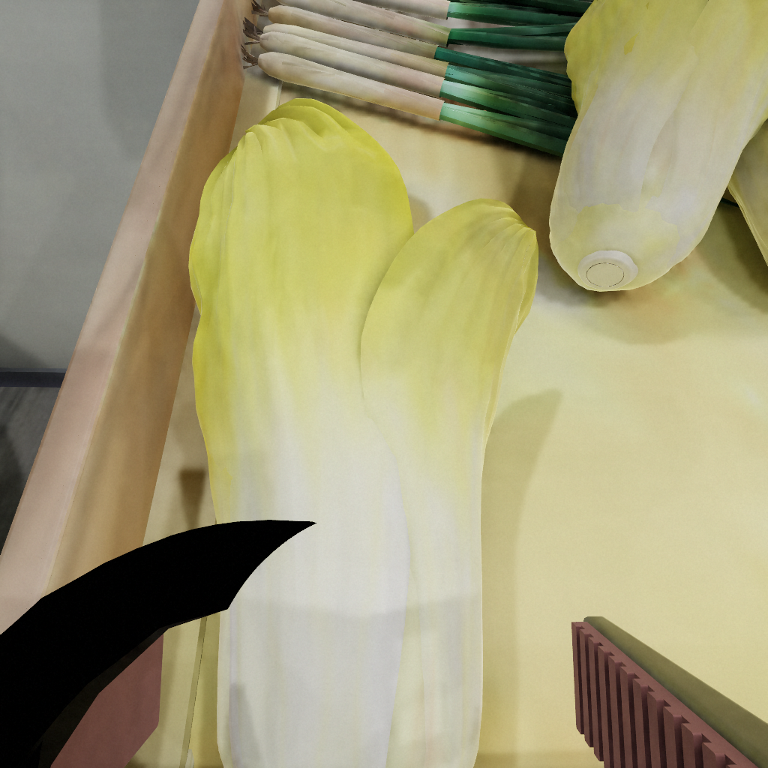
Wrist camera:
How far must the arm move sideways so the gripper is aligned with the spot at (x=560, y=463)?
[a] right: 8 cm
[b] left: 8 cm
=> a
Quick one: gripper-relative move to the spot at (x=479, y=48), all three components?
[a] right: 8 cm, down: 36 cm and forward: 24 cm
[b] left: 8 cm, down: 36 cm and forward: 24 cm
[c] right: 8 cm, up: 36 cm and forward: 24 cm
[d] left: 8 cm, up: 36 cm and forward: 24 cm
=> c
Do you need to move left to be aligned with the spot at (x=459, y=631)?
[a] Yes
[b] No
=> b
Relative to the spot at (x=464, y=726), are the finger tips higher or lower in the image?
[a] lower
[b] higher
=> b
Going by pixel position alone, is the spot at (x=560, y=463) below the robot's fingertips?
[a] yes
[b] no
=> b
